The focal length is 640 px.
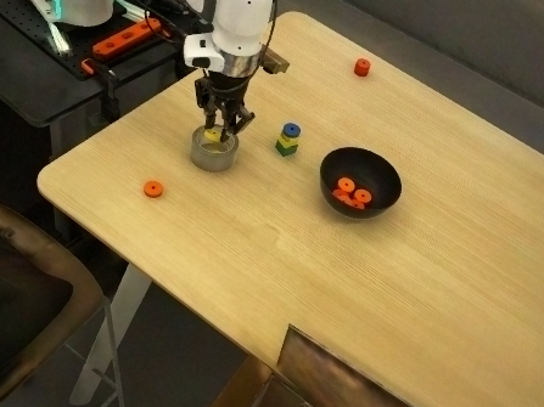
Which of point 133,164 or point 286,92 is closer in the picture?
point 133,164

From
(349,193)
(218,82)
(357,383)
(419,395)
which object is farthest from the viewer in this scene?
(349,193)

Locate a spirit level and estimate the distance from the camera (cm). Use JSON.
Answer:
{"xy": [112, 43], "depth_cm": 143.9}

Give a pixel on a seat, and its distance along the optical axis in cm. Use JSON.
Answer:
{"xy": [11, 377], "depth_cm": 119.7}

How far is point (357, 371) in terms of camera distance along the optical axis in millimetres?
964

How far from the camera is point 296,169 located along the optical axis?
53.12 inches

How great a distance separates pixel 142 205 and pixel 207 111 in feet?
0.729

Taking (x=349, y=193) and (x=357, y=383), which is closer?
(x=357, y=383)

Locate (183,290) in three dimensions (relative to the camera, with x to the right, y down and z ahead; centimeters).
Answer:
(-15.4, 15.2, 110.3)

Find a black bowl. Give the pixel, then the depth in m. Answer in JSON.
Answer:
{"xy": [336, 165], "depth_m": 1.342}

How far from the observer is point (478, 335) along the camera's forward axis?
117.0cm

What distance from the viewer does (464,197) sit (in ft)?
4.599

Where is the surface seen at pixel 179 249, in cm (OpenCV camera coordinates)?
(-16.8, 8.4, 115.7)

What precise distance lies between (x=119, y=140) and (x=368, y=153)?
20.22 inches

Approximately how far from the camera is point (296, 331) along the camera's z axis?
999 millimetres

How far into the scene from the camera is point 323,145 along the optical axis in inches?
55.72

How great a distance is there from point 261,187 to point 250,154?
0.302ft

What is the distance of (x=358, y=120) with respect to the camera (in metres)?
1.495

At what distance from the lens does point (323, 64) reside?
1.606m

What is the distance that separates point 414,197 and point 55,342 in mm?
796
